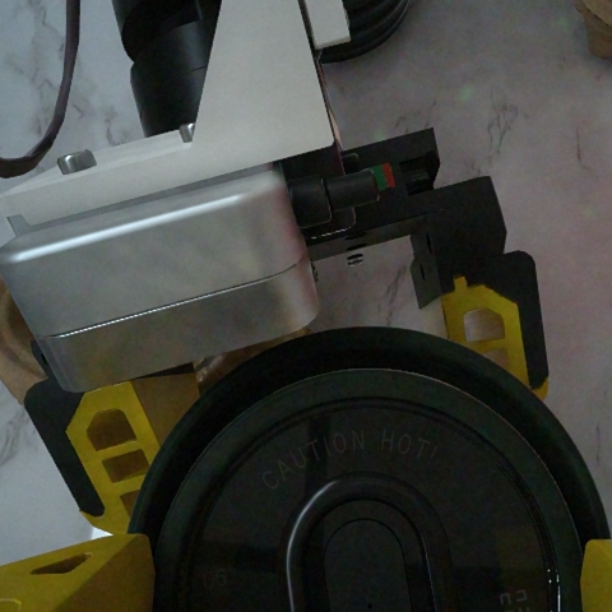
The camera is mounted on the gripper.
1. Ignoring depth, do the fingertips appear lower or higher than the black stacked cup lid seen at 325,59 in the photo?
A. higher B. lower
B. lower
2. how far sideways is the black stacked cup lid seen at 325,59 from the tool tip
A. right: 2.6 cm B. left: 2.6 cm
B. left: 2.6 cm
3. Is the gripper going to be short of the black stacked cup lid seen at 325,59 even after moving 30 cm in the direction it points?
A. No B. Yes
A. No
